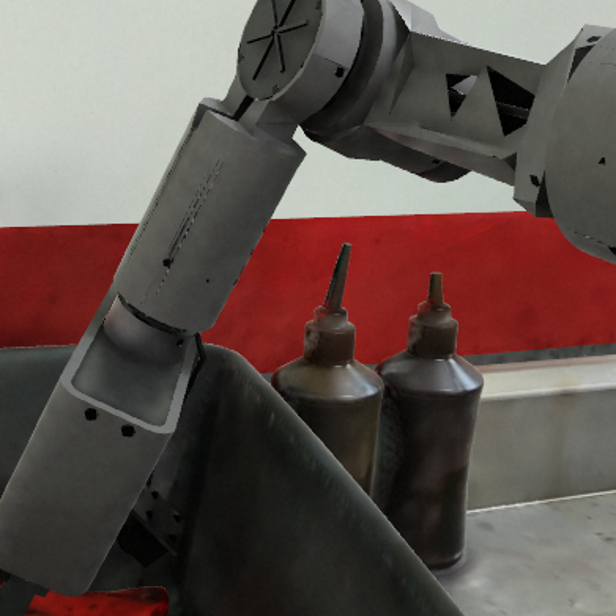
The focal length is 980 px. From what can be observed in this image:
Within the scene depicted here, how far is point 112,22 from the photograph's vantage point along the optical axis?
546 millimetres

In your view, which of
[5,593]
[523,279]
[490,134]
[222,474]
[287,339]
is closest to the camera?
[490,134]

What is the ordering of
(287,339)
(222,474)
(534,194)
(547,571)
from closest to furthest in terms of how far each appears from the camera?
(534,194)
(222,474)
(547,571)
(287,339)

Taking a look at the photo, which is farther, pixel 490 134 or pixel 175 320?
pixel 175 320

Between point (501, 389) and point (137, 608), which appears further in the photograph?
point (501, 389)

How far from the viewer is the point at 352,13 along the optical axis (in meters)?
0.356

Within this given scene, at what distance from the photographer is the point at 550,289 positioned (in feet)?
2.286

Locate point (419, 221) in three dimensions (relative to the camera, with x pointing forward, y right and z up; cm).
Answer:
(64.6, 7.4, 5.7)

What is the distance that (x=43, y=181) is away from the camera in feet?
1.825

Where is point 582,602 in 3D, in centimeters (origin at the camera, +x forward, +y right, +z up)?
(56.4, 15.8, -17.0)

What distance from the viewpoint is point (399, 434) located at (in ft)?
1.864

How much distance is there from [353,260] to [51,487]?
312mm

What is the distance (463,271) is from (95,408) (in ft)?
1.204

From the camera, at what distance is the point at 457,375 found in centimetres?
56.4

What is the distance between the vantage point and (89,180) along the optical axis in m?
0.565

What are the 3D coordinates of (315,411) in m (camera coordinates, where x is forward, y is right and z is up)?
(0.535, 0.004, -0.057)

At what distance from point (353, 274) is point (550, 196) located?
36.9 cm

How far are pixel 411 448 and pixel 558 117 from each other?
1.084 ft

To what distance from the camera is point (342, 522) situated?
38.4cm

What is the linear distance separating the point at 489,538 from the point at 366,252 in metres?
0.201

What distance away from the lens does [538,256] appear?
0.686m

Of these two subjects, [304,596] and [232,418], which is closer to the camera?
[304,596]

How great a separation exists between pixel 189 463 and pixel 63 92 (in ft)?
0.722
